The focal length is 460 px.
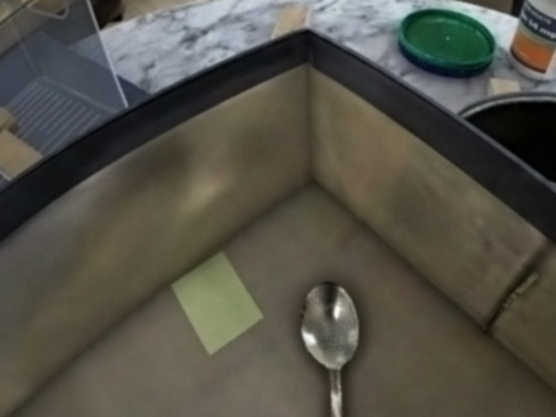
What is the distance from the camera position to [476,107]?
0.241 metres

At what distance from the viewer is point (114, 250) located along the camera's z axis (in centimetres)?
22.6

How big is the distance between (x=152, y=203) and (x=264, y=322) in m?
0.088

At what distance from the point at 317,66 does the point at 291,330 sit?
139 millimetres

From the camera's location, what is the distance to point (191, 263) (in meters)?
0.270

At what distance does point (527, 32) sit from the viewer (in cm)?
32.2

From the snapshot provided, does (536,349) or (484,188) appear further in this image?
(536,349)

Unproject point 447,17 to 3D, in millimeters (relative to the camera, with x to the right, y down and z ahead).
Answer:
(155, -187, 391)

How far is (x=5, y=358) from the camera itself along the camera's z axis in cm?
20.8

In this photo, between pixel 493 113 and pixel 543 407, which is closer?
pixel 543 407

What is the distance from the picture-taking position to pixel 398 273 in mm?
255

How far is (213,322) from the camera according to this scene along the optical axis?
0.249m

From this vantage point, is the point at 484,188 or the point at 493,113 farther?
the point at 493,113

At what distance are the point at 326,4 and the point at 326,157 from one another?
0.240m

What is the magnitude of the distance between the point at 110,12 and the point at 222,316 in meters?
0.440

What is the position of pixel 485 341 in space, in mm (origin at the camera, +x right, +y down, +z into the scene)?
(113, 72, 225)

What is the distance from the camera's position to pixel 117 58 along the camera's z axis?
412mm
